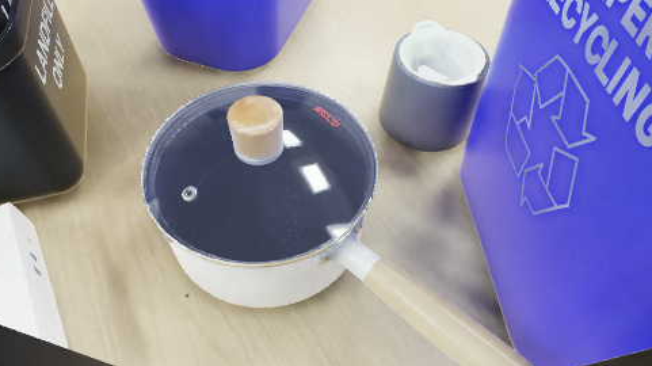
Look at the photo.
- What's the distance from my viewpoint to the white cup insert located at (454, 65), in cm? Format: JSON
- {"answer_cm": 43}
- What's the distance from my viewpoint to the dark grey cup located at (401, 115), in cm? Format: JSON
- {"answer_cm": 43}
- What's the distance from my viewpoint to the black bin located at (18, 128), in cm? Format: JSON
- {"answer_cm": 33}
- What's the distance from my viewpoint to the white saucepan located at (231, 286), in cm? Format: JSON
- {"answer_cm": 32}
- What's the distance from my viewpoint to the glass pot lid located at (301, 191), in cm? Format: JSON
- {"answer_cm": 30}
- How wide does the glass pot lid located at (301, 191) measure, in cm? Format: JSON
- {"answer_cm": 17}
